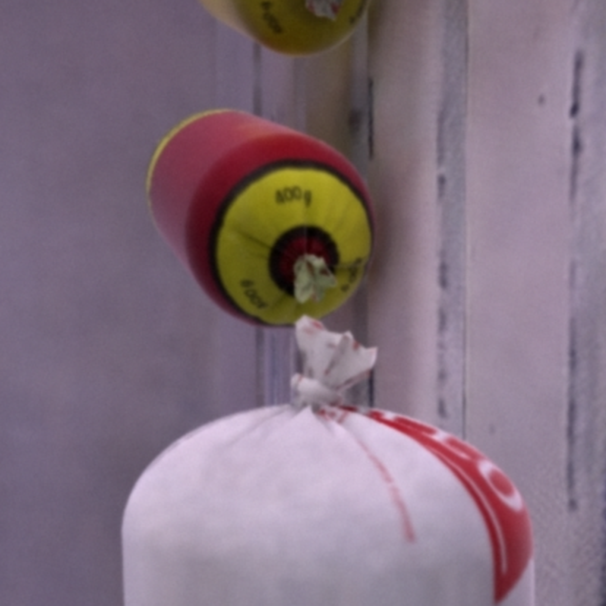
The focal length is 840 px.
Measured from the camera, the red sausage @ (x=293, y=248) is 254 mm away.
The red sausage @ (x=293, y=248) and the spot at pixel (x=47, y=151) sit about 300 mm from each other.
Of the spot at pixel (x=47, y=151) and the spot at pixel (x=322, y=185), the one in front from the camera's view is the spot at pixel (x=322, y=185).
